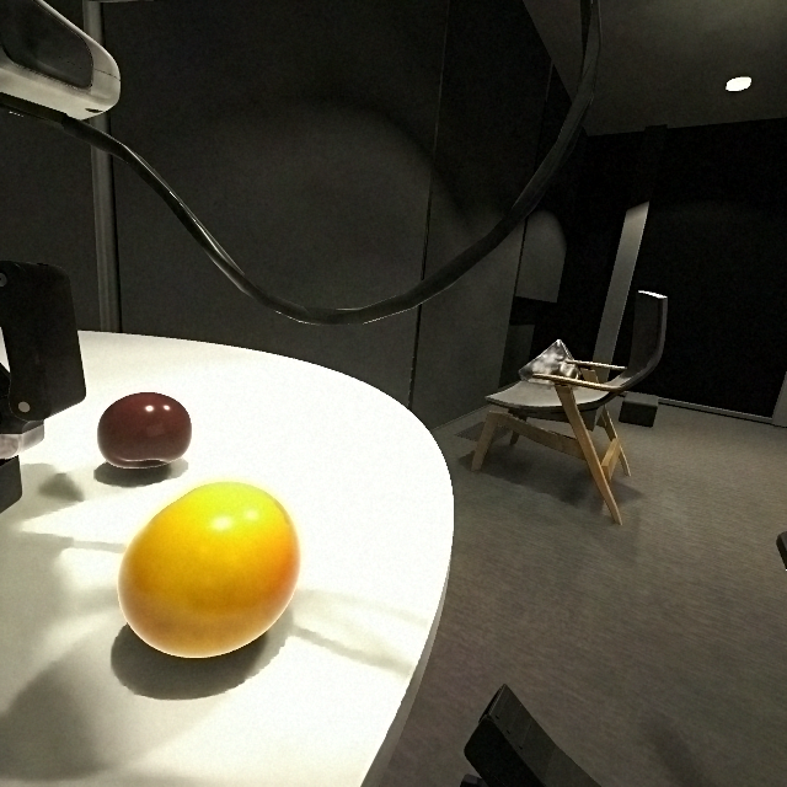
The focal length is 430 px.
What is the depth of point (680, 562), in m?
1.598
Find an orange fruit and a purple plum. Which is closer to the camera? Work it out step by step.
Orange fruit: pixel (201, 546), depth ≈ 13.1 cm
Purple plum: pixel (150, 419), depth ≈ 25.6 cm
Depths: 13.1 < 25.6
Closer: orange fruit
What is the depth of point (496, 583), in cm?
137.6
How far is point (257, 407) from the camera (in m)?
0.436
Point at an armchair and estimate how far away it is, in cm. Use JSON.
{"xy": [565, 403], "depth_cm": 189.8}
